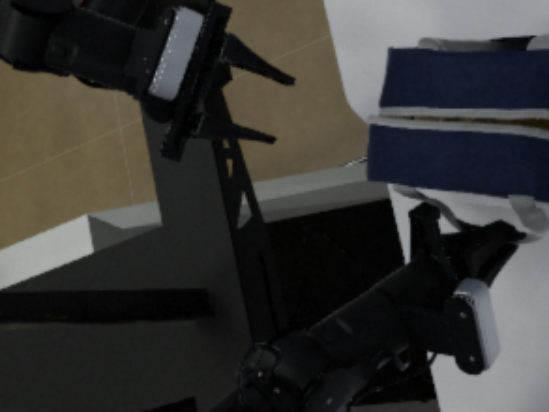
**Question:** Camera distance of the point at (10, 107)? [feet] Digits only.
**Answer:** 8.8

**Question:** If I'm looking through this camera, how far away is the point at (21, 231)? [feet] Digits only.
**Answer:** 8.6

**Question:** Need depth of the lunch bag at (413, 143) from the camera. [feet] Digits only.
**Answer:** 3.1

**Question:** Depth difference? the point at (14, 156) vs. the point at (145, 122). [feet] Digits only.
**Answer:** 4.1

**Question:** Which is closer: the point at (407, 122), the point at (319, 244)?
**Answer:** point at (407, 122)

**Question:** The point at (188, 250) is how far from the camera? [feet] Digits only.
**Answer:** 4.4

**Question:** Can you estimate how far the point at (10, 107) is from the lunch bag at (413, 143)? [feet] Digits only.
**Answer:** 6.2

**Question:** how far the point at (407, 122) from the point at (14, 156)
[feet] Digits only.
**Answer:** 6.0

